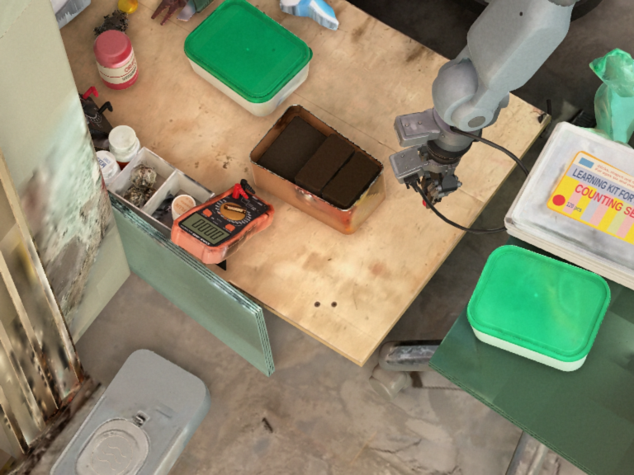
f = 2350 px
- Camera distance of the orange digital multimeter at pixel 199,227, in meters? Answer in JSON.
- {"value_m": 3.57}
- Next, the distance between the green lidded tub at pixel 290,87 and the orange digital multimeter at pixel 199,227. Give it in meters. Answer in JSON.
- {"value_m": 0.33}
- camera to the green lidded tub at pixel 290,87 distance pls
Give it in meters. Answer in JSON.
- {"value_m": 3.76}
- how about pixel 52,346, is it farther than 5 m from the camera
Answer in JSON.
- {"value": false}
